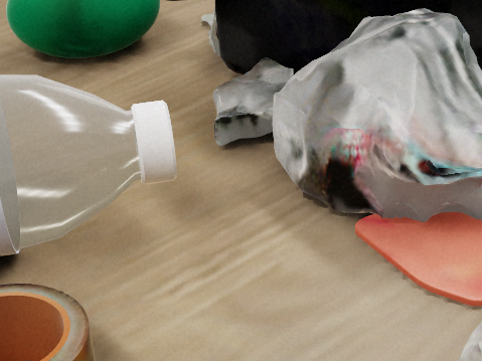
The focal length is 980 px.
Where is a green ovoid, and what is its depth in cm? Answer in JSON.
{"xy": [109, 0], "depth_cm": 46.0}
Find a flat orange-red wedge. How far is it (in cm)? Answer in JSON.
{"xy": [448, 266], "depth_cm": 31.4}
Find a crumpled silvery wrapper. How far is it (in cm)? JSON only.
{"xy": [375, 139], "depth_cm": 31.9}
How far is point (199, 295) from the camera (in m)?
0.314
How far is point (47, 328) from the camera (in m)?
0.281
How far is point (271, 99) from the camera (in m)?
0.394
